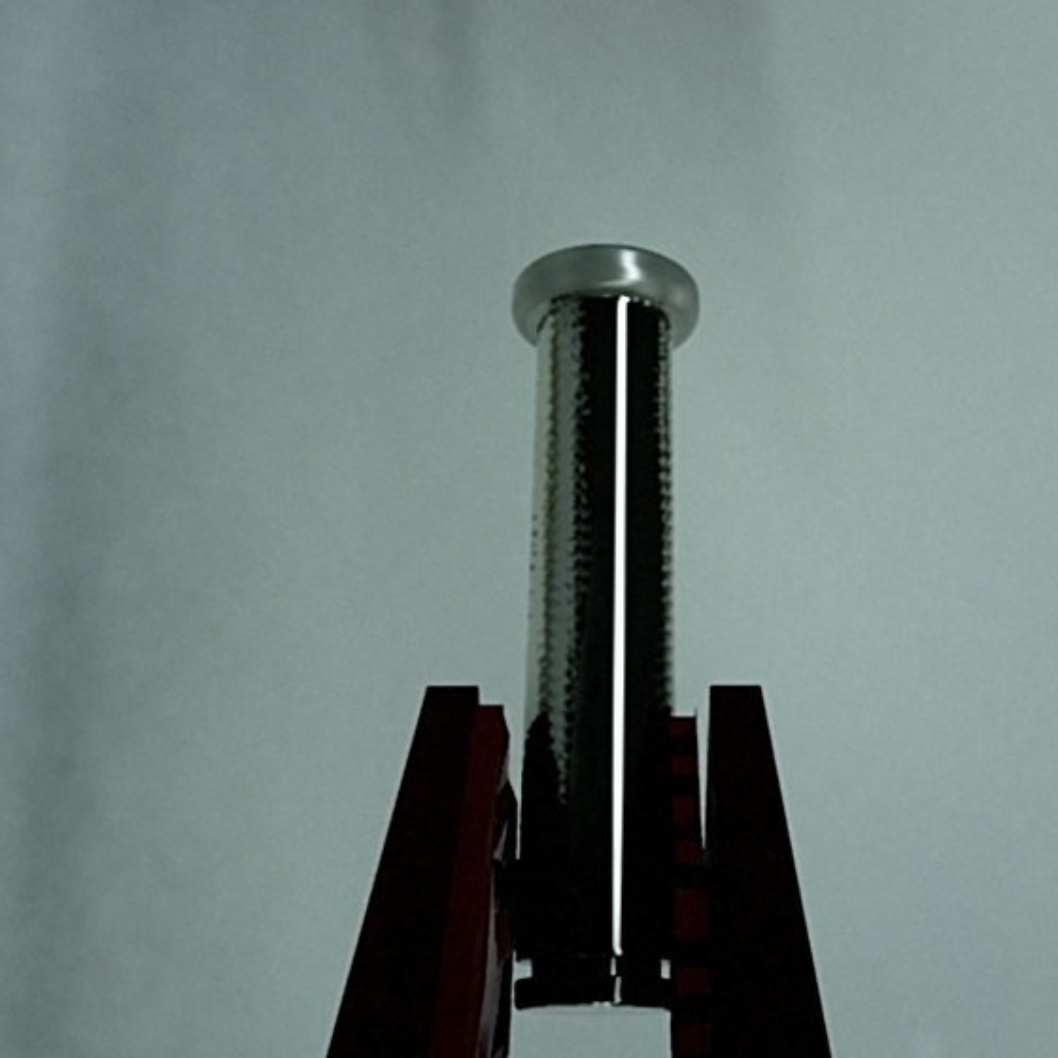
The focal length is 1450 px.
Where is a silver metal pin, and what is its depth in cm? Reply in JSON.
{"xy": [622, 297], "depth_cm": 12.1}
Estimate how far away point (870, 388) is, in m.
0.486
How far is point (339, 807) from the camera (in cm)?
33.9
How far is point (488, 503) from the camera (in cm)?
39.0
